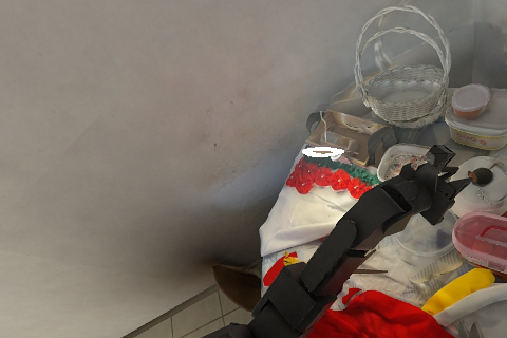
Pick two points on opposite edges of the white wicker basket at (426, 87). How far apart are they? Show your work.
Actual size ~ 20.2 cm
Edge pixels: (358, 68), (450, 55)
Apparent size = sqrt((450 - 358)**2 + (68 - 55)**2) = 93 px
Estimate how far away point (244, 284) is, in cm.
158.8
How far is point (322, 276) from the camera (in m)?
0.483
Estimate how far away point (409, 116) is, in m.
0.660
